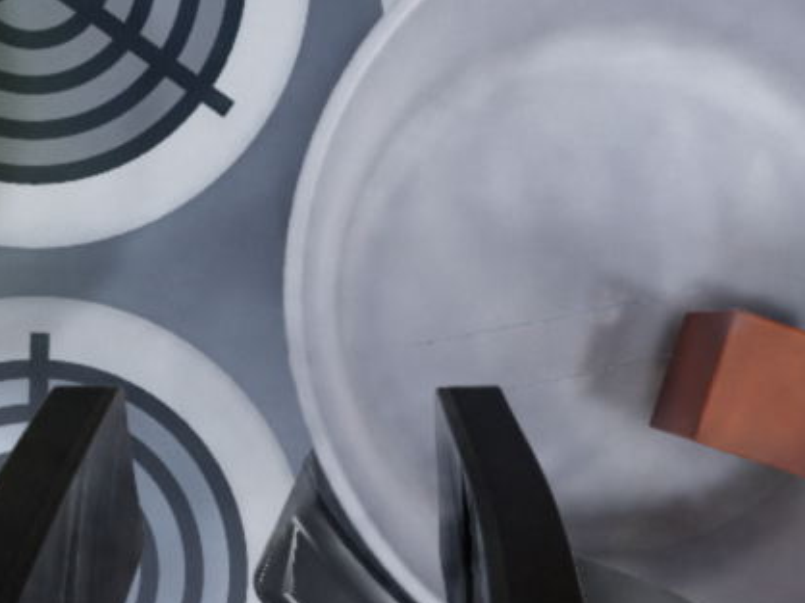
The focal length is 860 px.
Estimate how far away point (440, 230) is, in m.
0.181
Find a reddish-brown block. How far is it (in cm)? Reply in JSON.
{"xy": [746, 401], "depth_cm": 15.5}
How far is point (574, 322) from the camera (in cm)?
18.1
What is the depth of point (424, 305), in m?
0.181
